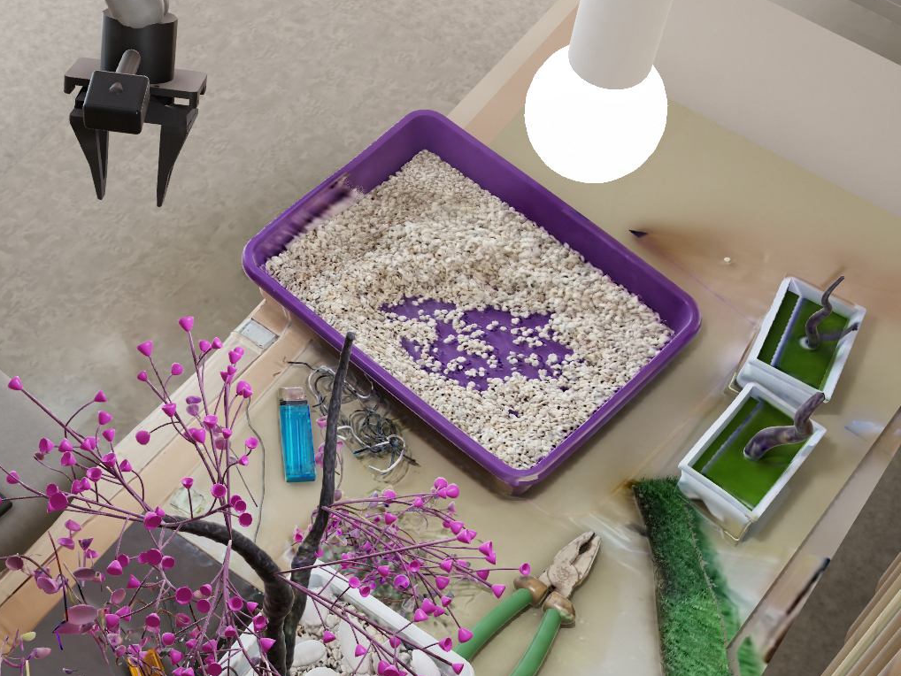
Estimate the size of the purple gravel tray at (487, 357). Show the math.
Physical span ≈ 32.2 cm
Edge pixels: (329, 177), (617, 412)
Span in the image = √((617 - 329)² + (412 - 177)²) = 372 px
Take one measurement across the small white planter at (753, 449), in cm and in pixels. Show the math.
Physical span ≈ 7.2 cm
Edge pixels: (716, 420), (789, 478)
Span in the image = √((789 - 716)² + (478 - 420)²) = 93 px
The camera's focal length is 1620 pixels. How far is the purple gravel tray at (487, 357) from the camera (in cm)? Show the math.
Distance from the camera = focal length × physical span / span in the image = 1620 × 32.2 / 372 = 140.2 cm
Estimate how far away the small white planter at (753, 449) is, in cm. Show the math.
Distance from the camera = focal length × physical span / span in the image = 1620 × 7.2 / 93 = 125.4 cm
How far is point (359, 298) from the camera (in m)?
1.358
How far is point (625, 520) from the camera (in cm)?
128.4
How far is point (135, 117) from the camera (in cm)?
115.9
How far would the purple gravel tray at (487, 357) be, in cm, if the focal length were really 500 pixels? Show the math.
Distance from the camera = focal length × physical span / span in the image = 500 × 32.2 / 372 = 43.3 cm
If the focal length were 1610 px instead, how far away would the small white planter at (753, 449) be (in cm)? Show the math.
Distance from the camera = focal length × physical span / span in the image = 1610 × 7.2 / 93 = 124.6 cm
